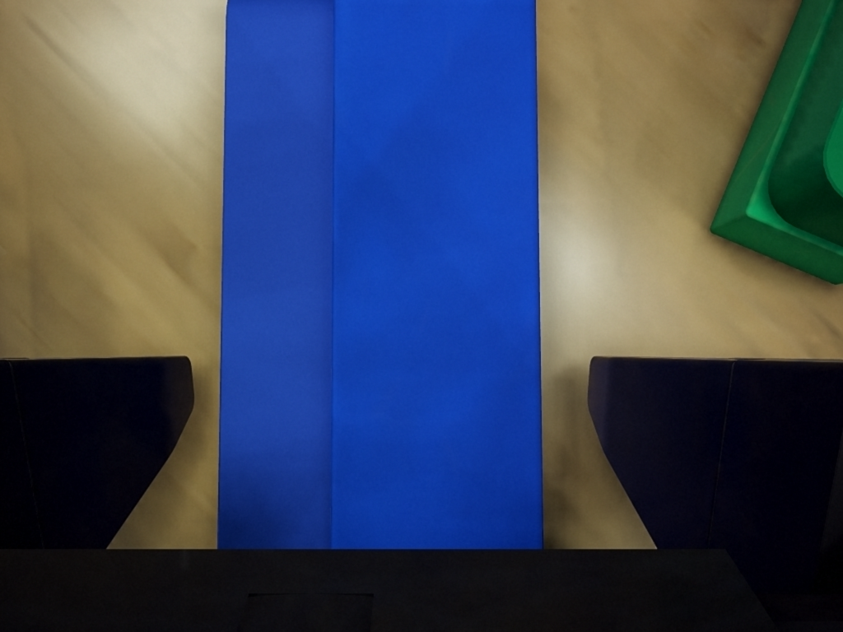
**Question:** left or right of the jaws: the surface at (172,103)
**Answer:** left

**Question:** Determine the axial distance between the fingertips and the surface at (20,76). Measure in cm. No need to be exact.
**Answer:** 4 centimetres

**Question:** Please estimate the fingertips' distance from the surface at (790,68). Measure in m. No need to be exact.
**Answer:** 0.11 metres

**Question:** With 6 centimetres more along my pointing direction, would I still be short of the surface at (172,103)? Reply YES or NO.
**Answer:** NO

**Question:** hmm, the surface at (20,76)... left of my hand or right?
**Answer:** left

